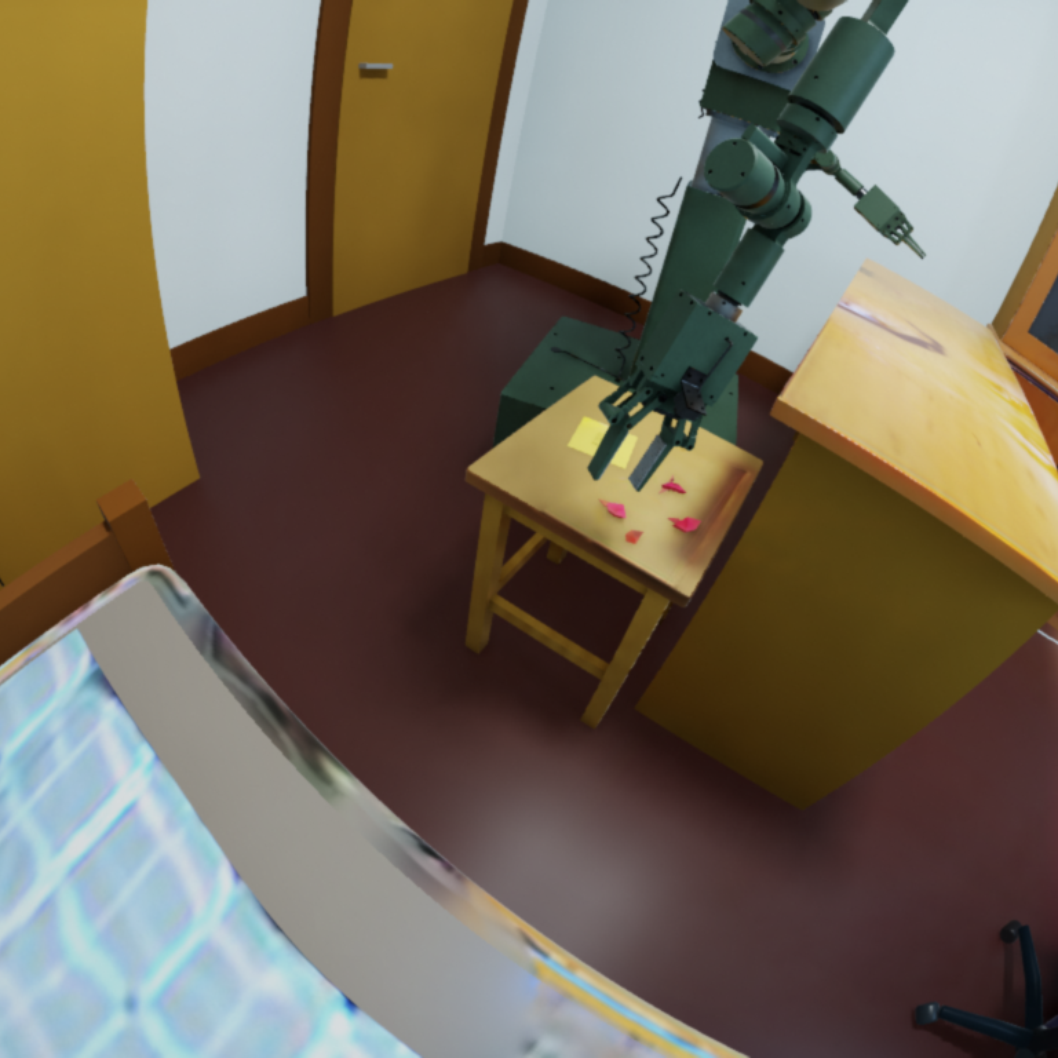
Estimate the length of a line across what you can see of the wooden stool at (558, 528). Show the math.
Actual size ≈ 36.5 cm
Edges: (465, 476), (690, 601)
Size in pixels = √((690 − 465)² + (601 − 476)²) = 257 px
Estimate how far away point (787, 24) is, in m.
0.516
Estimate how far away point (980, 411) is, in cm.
77.5
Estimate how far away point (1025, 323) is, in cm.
131.6
